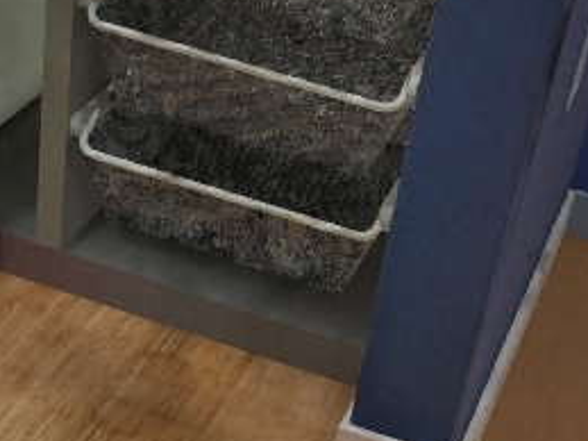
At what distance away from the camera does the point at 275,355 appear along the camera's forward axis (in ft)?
6.712

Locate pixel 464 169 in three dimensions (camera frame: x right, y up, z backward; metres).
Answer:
(0.188, 0.056, -1.606)

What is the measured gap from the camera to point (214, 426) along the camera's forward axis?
191.5 cm

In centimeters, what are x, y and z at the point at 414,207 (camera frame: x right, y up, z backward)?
(13.6, 1.4, -165.1)

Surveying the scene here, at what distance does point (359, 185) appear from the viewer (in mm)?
2289

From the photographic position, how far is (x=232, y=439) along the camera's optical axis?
1897 mm

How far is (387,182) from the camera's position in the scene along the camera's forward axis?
2307 millimetres

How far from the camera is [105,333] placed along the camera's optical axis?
2.055 m

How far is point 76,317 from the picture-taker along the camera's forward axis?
6.816 ft

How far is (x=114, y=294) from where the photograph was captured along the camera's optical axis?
2094 millimetres

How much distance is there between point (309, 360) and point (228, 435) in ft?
0.613

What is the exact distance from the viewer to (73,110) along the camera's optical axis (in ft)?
6.535

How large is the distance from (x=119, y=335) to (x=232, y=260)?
0.190 meters

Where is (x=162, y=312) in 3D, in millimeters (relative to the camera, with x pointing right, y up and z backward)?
(-187, -131, -2080)
